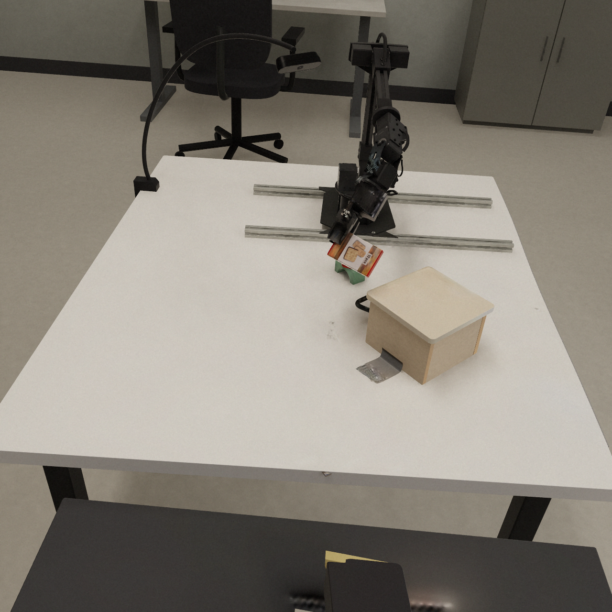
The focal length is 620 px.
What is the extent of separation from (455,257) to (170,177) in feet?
2.421

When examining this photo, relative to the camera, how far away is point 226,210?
1441 millimetres

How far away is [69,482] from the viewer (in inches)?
38.36

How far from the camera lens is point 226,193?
4.953 feet

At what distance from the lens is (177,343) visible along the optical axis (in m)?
1.045

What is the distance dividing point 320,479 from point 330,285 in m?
0.452

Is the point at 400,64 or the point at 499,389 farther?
the point at 400,64

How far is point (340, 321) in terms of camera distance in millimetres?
1120

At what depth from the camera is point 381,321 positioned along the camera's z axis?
1.018 meters

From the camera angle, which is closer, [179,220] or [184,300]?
[184,300]

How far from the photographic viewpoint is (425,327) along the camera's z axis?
37.15 inches

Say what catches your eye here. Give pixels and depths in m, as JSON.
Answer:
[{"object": "wooden drawer box", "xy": [448, 335], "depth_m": 0.944}]

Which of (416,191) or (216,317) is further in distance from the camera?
(416,191)

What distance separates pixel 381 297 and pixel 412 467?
0.279 metres

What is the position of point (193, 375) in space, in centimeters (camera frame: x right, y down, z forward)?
(-17.8, 11.0, 98.4)

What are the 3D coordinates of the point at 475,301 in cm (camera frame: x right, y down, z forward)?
(27.4, -0.7, 100.8)

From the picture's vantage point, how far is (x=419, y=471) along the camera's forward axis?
33.58 inches

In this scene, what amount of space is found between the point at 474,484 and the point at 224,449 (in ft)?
1.134
